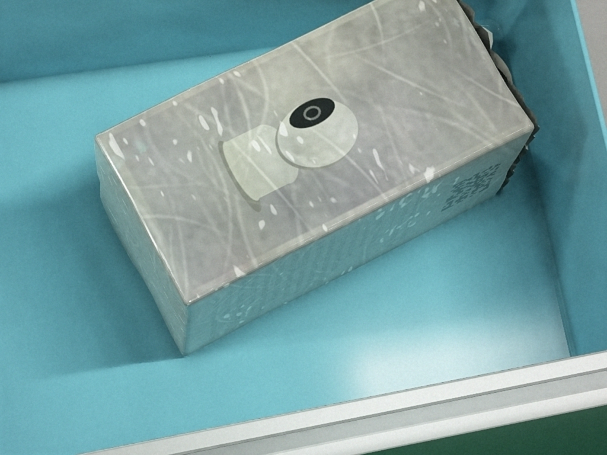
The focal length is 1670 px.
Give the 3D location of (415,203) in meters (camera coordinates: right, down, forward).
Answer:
(0.048, -0.010, 0.721)

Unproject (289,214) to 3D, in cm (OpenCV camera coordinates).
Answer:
(-0.6, -0.5, 68.8)

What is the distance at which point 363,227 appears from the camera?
0.71m

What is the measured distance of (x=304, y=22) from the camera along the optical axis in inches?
31.17

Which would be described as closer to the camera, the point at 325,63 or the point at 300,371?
the point at 325,63

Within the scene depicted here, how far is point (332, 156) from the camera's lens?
698mm

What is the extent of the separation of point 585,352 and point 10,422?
10.28 inches

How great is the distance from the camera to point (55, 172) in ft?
2.57

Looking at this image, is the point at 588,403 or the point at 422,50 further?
the point at 422,50

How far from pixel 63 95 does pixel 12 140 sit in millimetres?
33

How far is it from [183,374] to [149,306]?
3.6 centimetres

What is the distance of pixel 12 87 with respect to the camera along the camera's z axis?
0.79m

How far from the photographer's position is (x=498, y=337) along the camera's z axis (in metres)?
0.78

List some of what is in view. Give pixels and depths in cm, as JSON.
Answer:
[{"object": "grey box", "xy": [226, 188], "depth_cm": 69.0}]

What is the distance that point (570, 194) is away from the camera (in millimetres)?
757

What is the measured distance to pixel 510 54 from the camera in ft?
2.67

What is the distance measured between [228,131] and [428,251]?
13.6 centimetres

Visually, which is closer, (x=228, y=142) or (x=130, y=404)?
(x=228, y=142)
